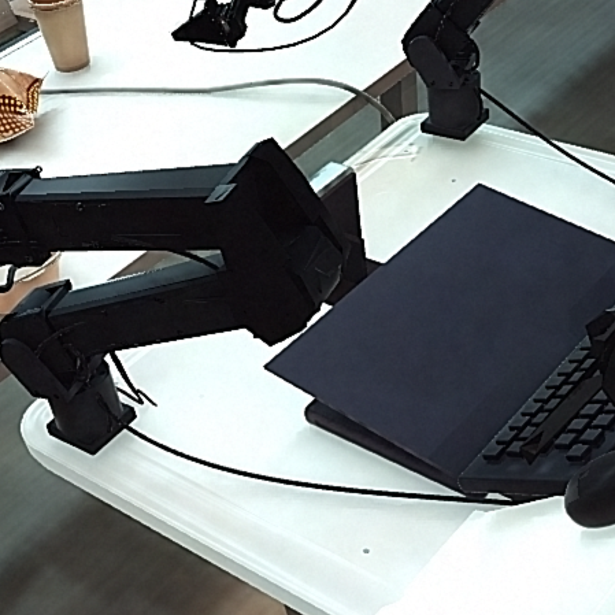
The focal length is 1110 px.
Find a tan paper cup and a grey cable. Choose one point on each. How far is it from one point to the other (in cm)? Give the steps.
Tan paper cup: at (63, 43), depth: about 154.5 cm
Grey cable: at (252, 82), depth: about 144.9 cm
Gap in the image plane: about 27.7 cm
Depth gap = 154.5 - 144.9 = 9.6 cm
Straight-line distance = sqrt(gap in the image plane^2 + depth gap^2) = sqrt(27.7^2 + 9.6^2) = 29.3 cm
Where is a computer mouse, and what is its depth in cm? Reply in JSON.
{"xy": [600, 482], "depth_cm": 70.3}
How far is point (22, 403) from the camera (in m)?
2.250
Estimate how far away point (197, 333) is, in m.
0.841
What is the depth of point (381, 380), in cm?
96.2
